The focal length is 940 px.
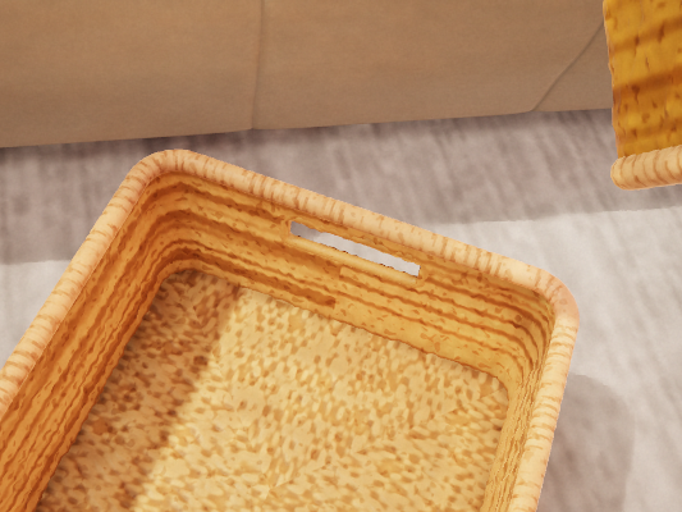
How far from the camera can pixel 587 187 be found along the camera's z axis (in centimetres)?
76.7

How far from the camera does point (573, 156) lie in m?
0.784

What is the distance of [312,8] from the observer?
1.864 feet

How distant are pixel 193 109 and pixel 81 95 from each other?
0.272ft

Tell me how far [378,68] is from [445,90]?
76 millimetres

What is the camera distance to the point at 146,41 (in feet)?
1.870

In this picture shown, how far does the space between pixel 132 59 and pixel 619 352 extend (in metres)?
0.396

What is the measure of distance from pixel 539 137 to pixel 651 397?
0.796ft

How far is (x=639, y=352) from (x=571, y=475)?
0.114 meters

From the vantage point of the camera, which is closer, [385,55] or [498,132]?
[385,55]

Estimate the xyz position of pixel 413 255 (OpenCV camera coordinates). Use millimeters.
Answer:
(45, 0, 586)

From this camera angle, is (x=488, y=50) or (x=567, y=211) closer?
(x=488, y=50)

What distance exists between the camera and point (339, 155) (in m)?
0.764

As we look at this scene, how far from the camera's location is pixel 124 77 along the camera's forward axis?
0.606m

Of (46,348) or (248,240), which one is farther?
(248,240)

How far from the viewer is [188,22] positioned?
56.1 cm

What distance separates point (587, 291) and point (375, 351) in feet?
0.574

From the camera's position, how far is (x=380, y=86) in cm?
67.3

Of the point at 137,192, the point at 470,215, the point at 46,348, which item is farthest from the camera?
the point at 470,215

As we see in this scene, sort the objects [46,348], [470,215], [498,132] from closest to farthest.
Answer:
[46,348] < [470,215] < [498,132]

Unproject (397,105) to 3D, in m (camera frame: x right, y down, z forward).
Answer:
(0.043, -0.114, 0.711)

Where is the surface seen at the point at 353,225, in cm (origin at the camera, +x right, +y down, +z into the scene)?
(0.8, -1.8, 57.8)

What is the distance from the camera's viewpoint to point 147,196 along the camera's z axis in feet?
1.971
